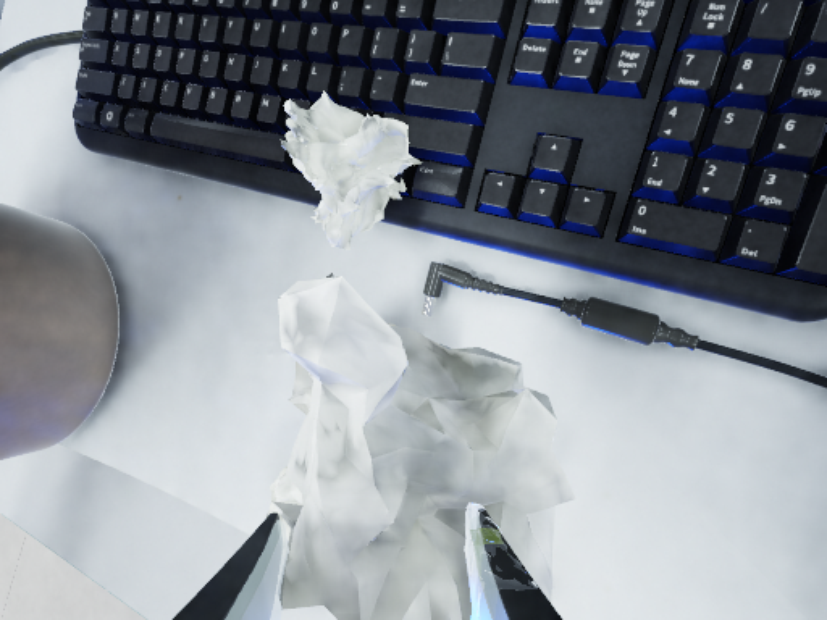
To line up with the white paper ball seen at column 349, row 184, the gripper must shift left.
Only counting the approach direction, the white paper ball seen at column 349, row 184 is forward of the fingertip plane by 12.8 centimetres.
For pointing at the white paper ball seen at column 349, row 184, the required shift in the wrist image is up.
